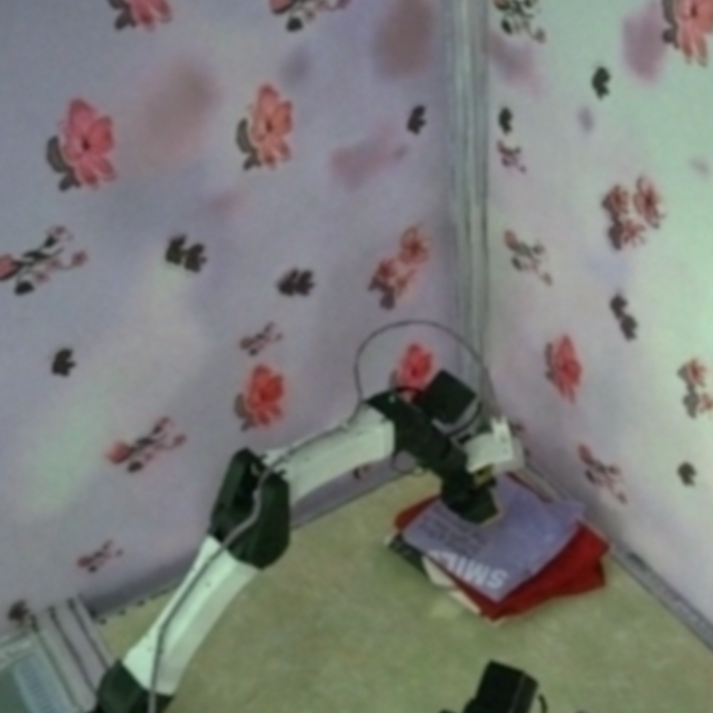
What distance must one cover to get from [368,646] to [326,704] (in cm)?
11.0

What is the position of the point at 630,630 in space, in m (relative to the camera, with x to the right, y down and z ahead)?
(0.391, 0.391, 1.706)

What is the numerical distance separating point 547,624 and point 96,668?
64.9cm

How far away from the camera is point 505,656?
168.9 centimetres

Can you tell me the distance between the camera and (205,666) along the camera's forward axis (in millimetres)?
1720

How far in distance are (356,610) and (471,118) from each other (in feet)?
2.416

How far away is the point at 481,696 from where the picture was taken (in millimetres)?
1136

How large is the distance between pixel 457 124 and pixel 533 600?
2.266 ft

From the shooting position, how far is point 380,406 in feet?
5.282

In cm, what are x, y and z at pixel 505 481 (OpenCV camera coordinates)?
(23.1, 19.4, 185.7)

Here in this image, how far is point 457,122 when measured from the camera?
1.719 meters

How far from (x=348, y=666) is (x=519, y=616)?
258 mm

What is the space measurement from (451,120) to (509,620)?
2.390 feet

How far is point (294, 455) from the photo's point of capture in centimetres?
152.2

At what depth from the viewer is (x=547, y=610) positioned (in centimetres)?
174.6

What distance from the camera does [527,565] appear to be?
1.713 meters

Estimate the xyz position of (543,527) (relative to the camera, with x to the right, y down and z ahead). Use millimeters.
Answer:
(274, 250, 1757)

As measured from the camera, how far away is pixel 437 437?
5.490ft
